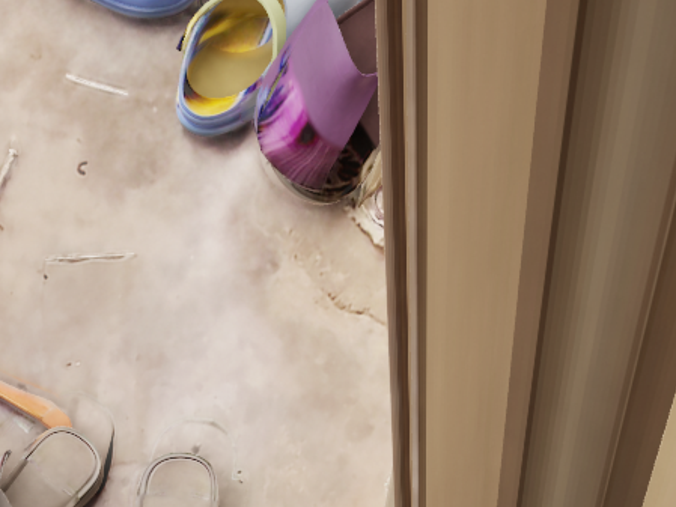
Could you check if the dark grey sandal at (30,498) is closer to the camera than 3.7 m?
yep
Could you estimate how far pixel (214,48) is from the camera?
2.3 m
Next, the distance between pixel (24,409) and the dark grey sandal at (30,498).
0.1 m
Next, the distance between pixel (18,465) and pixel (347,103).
0.5 m
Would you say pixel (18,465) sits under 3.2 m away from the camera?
yep
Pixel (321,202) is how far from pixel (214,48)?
0.2 m
